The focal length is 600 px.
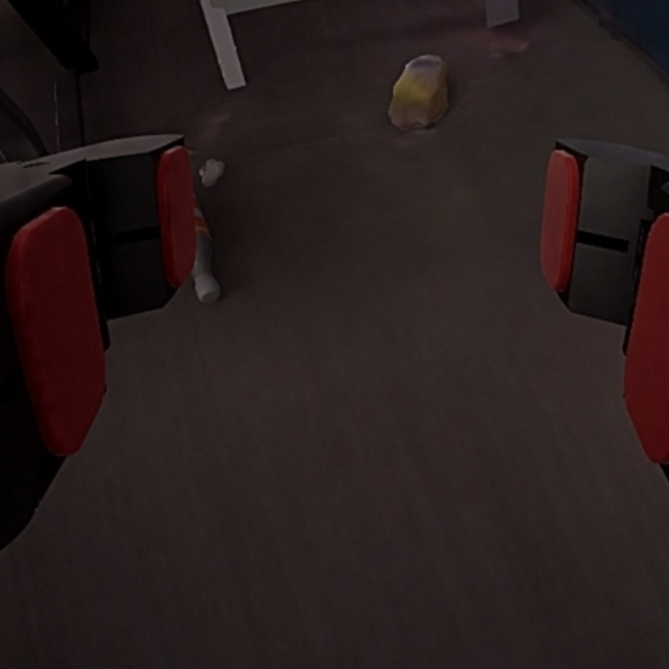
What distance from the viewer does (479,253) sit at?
2.451ft

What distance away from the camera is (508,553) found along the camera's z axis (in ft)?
1.92

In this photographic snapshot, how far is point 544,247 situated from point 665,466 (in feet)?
0.30

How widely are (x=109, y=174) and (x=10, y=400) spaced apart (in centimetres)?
7.1

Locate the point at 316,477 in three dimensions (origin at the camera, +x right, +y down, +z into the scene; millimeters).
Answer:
(-21, 155, 637)

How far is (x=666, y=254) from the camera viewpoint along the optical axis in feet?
0.25

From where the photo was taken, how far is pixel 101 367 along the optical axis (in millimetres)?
97

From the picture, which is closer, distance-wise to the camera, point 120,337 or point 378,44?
point 120,337

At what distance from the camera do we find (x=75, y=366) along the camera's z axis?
8.5 cm

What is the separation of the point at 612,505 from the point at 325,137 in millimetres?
635

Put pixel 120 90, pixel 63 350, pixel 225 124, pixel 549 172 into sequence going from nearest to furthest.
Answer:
1. pixel 63 350
2. pixel 549 172
3. pixel 225 124
4. pixel 120 90

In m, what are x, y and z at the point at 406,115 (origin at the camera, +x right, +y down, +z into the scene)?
(0.101, -0.318, 0.823)

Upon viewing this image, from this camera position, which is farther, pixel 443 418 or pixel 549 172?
pixel 443 418

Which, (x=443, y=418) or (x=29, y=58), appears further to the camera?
(x=29, y=58)

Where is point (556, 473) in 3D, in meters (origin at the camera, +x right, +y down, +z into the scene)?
(0.244, 0.155, 0.618)

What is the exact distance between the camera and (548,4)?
992mm

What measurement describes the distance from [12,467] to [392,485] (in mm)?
586

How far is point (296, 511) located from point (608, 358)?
1.342ft

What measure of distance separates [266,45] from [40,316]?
40.41 inches

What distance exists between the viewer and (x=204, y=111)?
89.6 centimetres

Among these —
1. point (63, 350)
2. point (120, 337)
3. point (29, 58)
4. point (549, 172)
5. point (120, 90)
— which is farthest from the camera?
point (29, 58)

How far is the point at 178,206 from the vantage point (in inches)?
5.64

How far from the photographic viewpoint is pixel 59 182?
87 millimetres
